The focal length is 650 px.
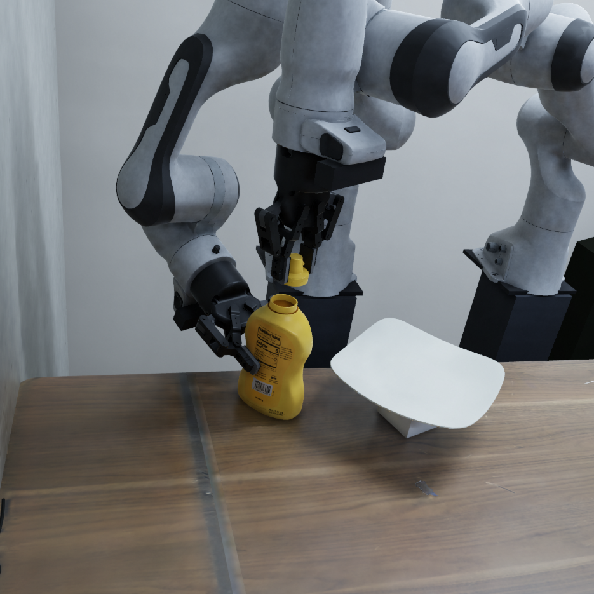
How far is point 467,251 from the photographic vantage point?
4.978 ft

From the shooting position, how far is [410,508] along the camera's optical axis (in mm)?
788

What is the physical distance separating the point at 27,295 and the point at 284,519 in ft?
1.704

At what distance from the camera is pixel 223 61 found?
2.648 ft

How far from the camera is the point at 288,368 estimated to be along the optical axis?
2.806 feet

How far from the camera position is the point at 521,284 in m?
1.374

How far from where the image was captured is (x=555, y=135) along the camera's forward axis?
1.259 m

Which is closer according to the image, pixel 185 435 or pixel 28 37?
pixel 185 435

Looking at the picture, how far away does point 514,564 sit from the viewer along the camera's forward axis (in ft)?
2.411

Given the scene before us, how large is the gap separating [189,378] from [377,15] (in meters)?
0.549

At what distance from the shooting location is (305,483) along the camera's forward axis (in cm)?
79.9

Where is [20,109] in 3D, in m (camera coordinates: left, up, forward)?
(0.381, 0.258, 0.895)

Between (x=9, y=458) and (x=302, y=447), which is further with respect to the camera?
(x=302, y=447)

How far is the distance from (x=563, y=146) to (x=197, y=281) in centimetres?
78.5

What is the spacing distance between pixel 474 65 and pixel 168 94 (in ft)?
1.234

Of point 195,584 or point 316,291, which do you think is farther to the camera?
point 316,291

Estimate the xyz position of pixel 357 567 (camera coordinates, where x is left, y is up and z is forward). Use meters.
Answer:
(-0.066, -0.292, 0.702)
